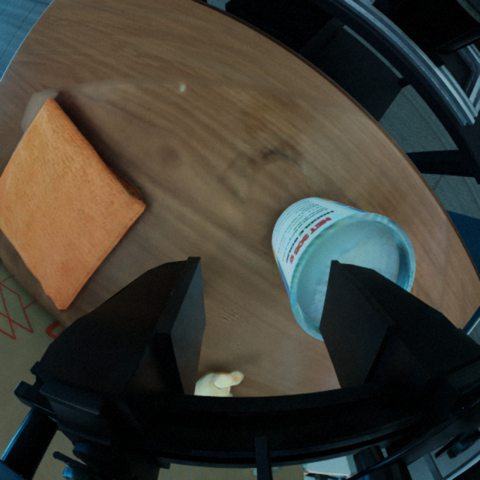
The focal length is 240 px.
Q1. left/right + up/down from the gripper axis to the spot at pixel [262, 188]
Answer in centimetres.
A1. right by 0.8 centimetres, up by 2.1 centimetres

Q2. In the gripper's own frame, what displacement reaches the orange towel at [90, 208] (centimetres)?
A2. left by 12.4 centimetres, up by 1.1 centimetres, forward by 10.0 centimetres

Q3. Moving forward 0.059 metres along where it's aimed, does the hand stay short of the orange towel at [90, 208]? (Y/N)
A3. Y

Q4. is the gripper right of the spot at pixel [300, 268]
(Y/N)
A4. N

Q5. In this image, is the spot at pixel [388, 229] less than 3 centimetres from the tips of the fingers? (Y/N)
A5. N

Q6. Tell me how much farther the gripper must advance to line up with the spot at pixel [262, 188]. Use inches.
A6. 4.2 inches

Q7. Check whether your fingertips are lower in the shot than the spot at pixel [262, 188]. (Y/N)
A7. Y

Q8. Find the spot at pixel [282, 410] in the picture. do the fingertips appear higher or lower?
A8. higher

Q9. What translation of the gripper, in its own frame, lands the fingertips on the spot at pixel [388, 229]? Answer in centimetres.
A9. right by 6.2 centimetres, up by 1.2 centimetres, forward by 3.3 centimetres

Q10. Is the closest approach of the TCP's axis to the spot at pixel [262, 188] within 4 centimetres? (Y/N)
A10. Y

